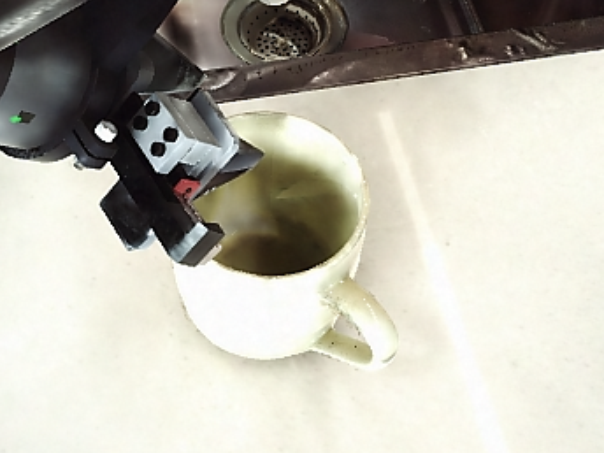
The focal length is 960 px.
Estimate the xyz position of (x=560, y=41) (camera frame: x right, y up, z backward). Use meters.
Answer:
(0.155, 0.111, -0.587)

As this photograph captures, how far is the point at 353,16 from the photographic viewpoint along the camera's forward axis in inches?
34.71

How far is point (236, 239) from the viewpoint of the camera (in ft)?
1.63

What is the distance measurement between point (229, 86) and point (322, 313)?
17.9 centimetres

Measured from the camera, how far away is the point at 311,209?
48.2cm

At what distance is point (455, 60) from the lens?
0.57 metres

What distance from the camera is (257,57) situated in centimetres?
85.6

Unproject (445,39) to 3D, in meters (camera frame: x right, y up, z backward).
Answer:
(0.086, 0.112, -0.583)

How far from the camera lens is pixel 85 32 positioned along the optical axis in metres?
0.32

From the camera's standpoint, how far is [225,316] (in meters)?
0.42

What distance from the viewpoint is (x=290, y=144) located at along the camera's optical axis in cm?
44.8

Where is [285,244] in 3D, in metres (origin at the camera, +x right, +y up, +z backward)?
(-0.009, -0.010, -0.496)

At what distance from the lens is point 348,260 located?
1.337ft
